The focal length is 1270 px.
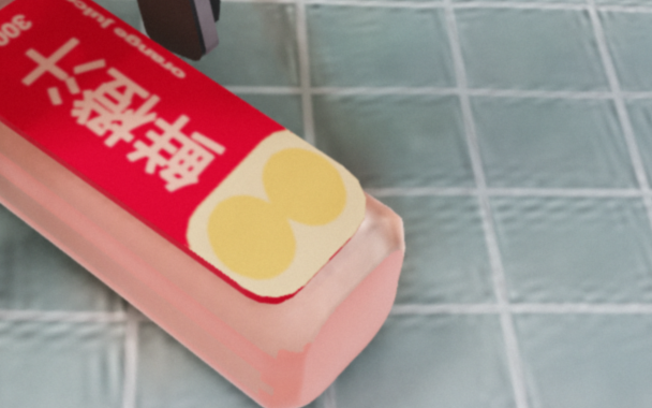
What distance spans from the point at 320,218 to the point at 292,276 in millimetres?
17

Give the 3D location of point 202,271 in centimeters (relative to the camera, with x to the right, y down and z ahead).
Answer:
(-2.7, 1.5, 28.4)

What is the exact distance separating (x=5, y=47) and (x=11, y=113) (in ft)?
0.072

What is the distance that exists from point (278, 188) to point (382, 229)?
0.026 metres

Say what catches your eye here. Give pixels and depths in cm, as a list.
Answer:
- orange juice bottle (193,230): 28.3 cm

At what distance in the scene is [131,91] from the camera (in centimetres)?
30.7

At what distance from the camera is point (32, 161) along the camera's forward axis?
0.997ft

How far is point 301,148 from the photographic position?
0.986 ft

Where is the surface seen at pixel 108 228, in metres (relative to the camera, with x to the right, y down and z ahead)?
(-0.050, 0.005, 0.297)

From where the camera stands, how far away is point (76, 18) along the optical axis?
32.1 centimetres

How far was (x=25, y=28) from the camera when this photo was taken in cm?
31.7

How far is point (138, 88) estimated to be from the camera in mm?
308

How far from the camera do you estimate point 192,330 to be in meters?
0.300

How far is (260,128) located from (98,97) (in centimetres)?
3.9

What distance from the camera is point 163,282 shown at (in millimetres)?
295
